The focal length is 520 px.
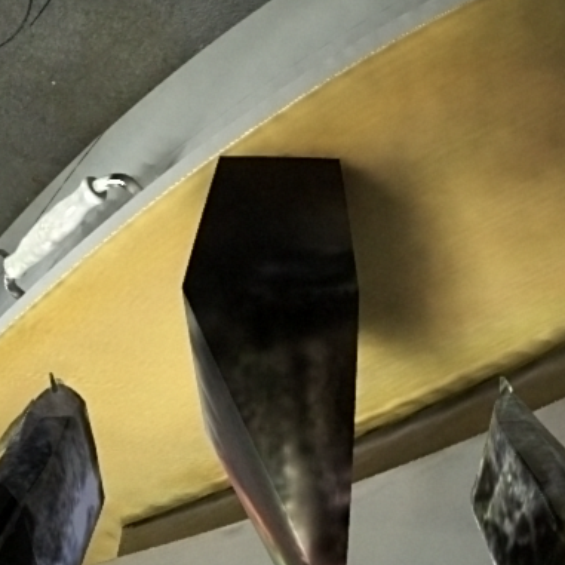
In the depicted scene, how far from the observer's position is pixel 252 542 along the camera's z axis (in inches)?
10.13

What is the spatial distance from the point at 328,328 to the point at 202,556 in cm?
21.7

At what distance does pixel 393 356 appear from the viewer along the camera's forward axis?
0.253 meters

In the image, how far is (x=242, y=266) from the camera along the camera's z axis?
13.6cm

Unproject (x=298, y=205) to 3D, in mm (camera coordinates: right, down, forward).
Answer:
(5, -24, 161)

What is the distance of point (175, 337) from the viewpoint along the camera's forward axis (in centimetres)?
24.9

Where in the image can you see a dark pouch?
(294, 224)

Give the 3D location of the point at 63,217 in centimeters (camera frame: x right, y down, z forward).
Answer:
(-13.2, -4.3, 29.7)

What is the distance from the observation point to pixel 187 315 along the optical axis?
0.133 m

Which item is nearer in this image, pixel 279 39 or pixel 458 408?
pixel 458 408

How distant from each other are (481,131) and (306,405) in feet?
0.406

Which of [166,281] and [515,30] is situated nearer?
[515,30]

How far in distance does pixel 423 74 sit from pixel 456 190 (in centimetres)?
4.9

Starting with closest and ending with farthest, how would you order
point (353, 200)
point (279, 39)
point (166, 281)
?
point (353, 200) < point (166, 281) < point (279, 39)

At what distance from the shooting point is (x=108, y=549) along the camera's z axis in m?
0.425

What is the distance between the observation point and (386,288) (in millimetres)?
227

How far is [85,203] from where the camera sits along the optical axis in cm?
29.4

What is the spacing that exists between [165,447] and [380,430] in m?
0.133
